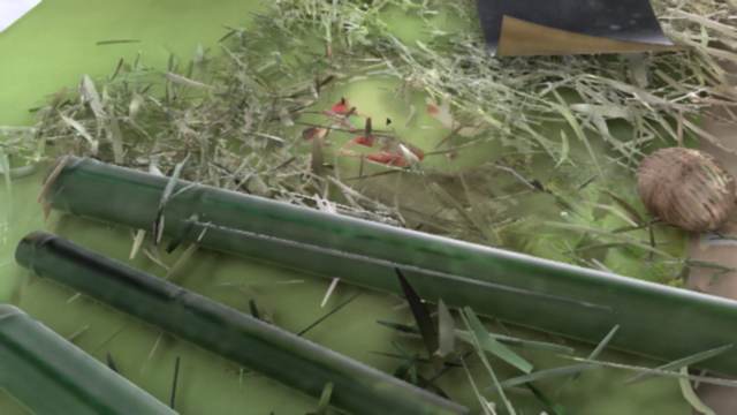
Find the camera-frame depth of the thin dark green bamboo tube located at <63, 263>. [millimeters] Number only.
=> 386
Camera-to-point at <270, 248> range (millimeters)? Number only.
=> 387
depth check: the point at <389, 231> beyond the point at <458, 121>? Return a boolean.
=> false
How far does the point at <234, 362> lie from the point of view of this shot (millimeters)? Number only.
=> 352
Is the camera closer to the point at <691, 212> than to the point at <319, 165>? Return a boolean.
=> true
